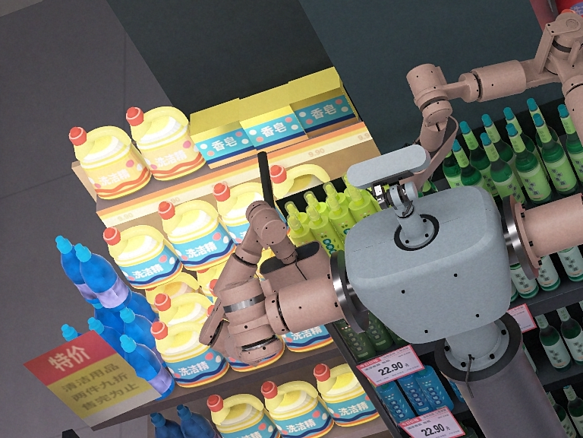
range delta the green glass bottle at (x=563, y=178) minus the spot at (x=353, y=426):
-78 cm
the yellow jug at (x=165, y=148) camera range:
441 cm
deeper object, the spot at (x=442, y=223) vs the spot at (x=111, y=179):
the spot at (x=111, y=179)
